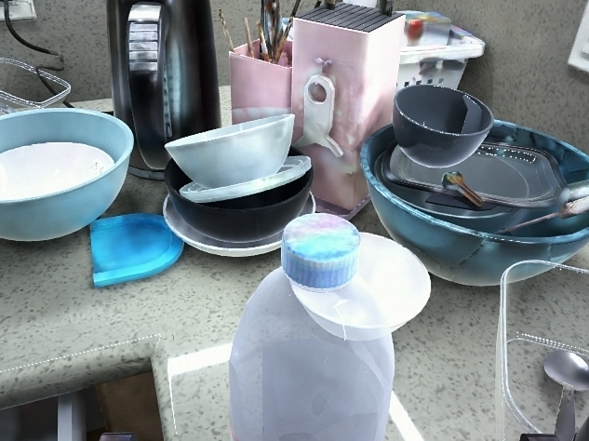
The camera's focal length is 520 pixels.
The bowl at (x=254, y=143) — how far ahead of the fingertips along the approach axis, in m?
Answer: About 0.414 metres.
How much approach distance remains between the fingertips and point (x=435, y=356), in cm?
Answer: Approx. 28.9 centimetres.
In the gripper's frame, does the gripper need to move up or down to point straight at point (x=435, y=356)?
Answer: In the gripper's own frame, the vertical direction toward point (x=435, y=356) is down.
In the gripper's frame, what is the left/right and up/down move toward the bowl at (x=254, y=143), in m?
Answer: It's 0.040 metres to the left and 0.044 metres down in the gripper's frame.
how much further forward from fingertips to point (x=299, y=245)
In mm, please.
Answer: Roughly 84 millimetres.
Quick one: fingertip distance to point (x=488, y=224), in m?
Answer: I'd put it at 0.432 metres.
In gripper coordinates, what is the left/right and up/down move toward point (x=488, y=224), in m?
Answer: The sideways and vertical offset from the gripper's axis to point (x=488, y=224) is 0.193 metres to the right and 0.115 metres down.
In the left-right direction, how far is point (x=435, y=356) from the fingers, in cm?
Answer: For point (x=435, y=356): 12.8 centimetres to the right.
